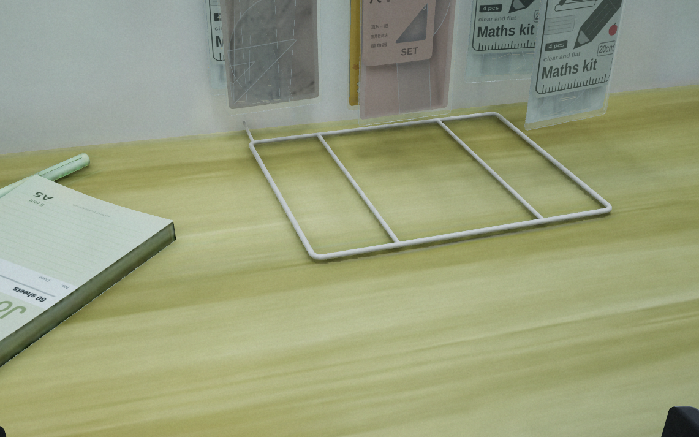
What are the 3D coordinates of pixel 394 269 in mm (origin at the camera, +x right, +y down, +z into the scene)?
(32, 37, 586)

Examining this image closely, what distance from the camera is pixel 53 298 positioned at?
0.520 m

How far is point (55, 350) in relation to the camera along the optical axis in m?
0.502

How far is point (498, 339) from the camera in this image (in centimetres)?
51.9

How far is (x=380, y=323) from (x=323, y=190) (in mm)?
185

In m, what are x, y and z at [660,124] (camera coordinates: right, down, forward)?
(0.313, -0.095, 0.822)

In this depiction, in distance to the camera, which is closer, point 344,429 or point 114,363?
point 344,429

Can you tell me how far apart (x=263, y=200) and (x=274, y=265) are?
9.6 centimetres

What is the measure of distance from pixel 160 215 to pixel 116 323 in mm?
139

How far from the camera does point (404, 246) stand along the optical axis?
607mm

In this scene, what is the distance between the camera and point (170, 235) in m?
0.607

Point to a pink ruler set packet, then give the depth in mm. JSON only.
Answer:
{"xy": [427, 10], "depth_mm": 645}

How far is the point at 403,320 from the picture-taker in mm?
534

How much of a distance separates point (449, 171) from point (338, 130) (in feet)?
0.429

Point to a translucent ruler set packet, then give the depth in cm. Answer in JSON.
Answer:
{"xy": [268, 45], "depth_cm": 67.0}

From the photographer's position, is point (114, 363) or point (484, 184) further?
point (484, 184)

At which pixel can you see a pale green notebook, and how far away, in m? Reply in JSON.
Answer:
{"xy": [19, 278], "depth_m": 0.540}

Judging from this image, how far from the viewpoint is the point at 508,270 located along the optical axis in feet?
1.928

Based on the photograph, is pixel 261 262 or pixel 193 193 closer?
pixel 261 262

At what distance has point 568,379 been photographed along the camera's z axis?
0.488 meters
